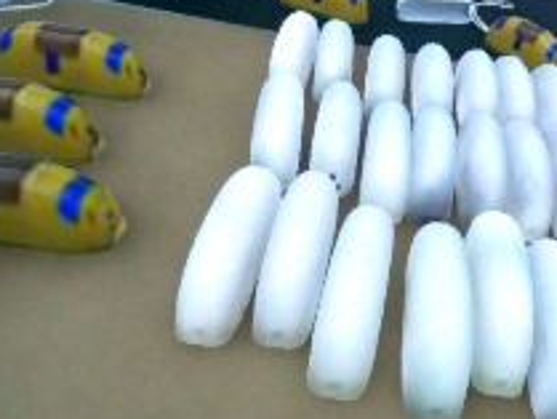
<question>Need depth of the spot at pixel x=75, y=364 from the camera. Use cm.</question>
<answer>25.4 centimeters.</answer>
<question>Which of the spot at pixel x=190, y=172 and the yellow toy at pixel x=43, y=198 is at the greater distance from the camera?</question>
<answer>The spot at pixel x=190, y=172.</answer>
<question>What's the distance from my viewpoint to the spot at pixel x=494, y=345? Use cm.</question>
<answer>21.9 centimeters.</answer>
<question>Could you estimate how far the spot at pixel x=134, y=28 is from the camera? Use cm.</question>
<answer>45.3 centimeters.</answer>
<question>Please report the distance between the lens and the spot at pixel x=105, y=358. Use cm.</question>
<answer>25.5 centimeters.</answer>
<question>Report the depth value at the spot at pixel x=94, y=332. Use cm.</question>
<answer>26.3 centimeters.</answer>
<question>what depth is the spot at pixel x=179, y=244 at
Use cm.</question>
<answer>29.5 centimeters.</answer>
